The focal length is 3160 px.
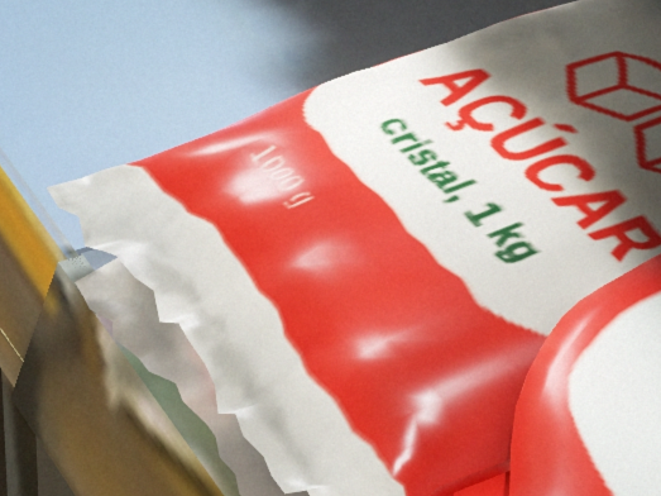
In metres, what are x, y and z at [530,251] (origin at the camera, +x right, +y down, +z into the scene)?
(0.047, 0.001, 0.751)

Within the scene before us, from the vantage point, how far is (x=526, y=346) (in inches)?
28.72

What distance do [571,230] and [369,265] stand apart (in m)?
0.050

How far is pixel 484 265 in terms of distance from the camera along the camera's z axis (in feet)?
2.453

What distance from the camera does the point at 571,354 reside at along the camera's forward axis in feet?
2.339

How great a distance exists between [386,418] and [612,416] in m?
0.056

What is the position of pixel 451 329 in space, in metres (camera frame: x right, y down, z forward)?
(0.028, 0.019, 0.734)

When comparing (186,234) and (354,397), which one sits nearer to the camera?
(354,397)

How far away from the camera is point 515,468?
2.307ft

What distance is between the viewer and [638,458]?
687 millimetres

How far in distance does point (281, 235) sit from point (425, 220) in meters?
0.035

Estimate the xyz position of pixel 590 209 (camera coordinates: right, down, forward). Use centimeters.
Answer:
(6.3, -0.9, 76.6)

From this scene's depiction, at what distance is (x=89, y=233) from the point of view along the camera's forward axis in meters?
0.803

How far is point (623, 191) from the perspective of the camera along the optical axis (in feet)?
2.533

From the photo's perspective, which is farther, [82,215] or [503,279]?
[82,215]

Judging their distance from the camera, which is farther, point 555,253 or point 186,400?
point 186,400

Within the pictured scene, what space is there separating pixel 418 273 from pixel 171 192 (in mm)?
78

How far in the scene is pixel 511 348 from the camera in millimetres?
729

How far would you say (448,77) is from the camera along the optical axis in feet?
2.658

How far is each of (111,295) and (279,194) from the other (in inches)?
3.25

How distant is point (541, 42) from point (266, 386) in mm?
134
